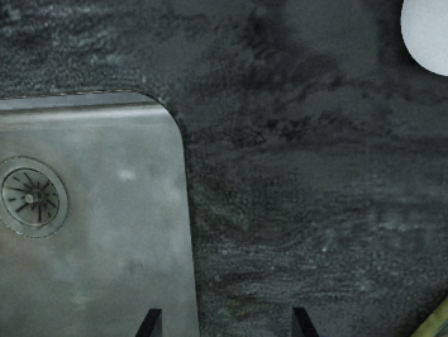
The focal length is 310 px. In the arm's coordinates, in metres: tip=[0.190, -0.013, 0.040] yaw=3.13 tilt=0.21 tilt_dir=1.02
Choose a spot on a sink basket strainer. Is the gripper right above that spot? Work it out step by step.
Sink basket strainer: pixel (37, 194)
Going straight down, the gripper lands at: (234, 265)
Error right in the picture: about -0.293 m
Error up in the picture: about 0.003 m
Picture right, in the arm's axes = (cos(yaw), sin(yaw)) = (cos(3.13), sin(3.13)) = (-1.000, 0.012)
Picture up, in the arm's axes = (-sin(yaw), cos(yaw)) = (-0.012, -1.000)
Move = error right * picture right + error up * picture up = -0.293 * (-1.000, 0.012) + 0.003 * (-0.012, -1.000) = (0.293, -0.007) m
Target = tip + move = (0.190, -0.013) + (0.293, -0.007) = (0.483, -0.020) m
Length of the move = sqrt(0.293^2 + (-0.007)^2) = 0.293 m
Lined up (within 0.02 m)? 0.293 >= 0.02, so no
